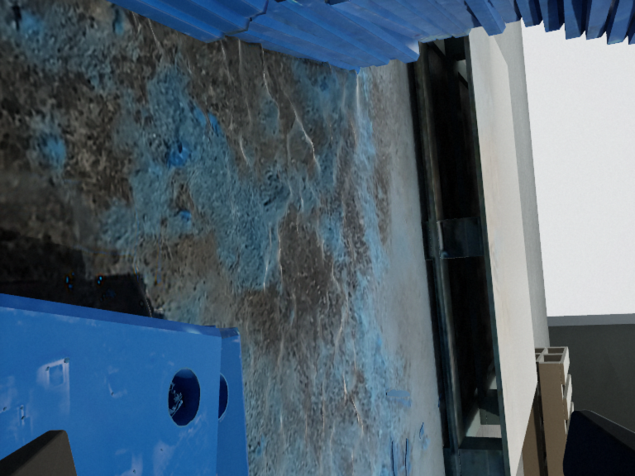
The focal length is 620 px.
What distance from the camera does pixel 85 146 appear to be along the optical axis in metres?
0.528

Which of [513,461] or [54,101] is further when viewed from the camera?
[513,461]

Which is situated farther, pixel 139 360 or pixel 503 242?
pixel 503 242

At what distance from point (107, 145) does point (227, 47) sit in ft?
0.921

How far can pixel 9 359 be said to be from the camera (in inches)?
11.93

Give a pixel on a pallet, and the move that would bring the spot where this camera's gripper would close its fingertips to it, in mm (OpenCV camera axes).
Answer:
(511,327), offset (586, 233, 1761)

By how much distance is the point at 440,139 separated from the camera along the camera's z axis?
1.990 meters

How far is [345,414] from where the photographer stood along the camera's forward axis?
1.030m

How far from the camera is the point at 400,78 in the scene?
157.5cm

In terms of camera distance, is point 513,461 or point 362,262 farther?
point 513,461

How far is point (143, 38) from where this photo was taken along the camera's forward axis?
1.992 feet

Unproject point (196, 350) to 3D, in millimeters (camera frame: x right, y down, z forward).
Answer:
(-88, 82, 448)

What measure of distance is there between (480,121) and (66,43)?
51.23 inches

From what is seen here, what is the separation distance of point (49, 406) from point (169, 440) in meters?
0.109

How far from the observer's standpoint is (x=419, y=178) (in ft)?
5.488

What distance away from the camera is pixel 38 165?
18.63 inches

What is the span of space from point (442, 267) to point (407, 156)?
0.315 m

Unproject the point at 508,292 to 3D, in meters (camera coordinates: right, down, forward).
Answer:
(0.585, 0.168, 1.893)
